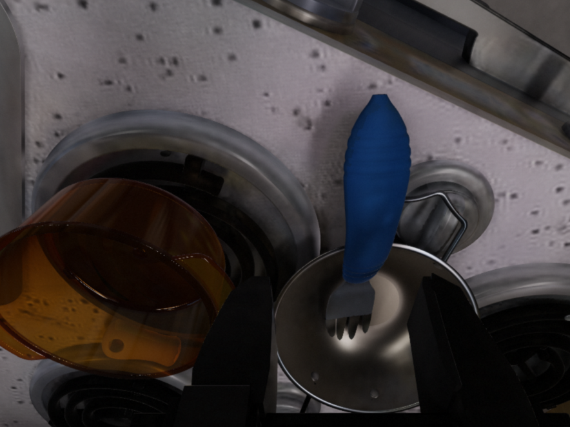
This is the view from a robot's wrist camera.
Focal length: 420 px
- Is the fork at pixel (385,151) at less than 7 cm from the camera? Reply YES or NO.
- NO
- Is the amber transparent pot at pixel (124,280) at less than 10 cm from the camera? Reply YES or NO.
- NO
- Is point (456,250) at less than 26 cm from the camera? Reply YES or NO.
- YES
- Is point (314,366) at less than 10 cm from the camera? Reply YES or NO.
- NO
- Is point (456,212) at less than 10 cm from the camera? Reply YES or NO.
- NO
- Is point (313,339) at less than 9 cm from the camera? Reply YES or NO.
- NO
